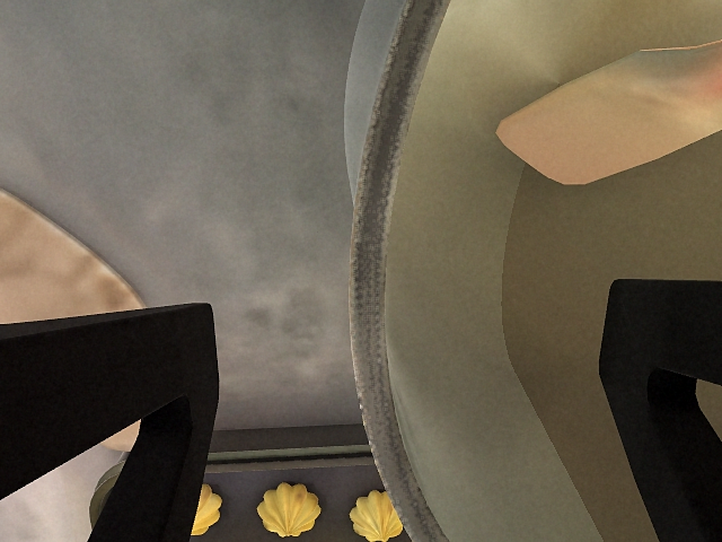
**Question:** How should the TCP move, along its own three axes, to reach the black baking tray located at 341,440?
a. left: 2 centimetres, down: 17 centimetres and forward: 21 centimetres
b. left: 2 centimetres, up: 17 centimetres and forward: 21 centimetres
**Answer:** a.

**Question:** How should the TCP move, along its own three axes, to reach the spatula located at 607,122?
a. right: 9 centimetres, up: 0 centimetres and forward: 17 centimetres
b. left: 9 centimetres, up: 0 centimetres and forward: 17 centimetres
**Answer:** a.

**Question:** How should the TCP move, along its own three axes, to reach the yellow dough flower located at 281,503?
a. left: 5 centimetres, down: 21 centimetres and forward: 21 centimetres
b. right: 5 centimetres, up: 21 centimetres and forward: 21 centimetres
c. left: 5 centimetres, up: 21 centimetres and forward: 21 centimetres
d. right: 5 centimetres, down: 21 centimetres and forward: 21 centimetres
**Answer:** a.

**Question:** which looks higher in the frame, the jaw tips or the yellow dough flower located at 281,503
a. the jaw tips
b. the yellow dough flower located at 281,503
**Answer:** a.

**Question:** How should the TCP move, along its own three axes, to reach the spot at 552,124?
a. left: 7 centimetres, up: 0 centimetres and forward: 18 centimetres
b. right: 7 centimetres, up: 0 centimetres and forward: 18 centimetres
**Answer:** b.

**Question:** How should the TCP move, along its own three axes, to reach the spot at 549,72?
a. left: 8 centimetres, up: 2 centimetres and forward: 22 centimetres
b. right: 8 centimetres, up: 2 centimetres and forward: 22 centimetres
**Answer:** b.

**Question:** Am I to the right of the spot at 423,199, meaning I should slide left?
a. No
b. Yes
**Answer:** a.

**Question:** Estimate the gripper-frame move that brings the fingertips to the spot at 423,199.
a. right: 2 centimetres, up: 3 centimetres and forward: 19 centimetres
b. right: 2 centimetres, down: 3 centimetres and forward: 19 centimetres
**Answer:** b.

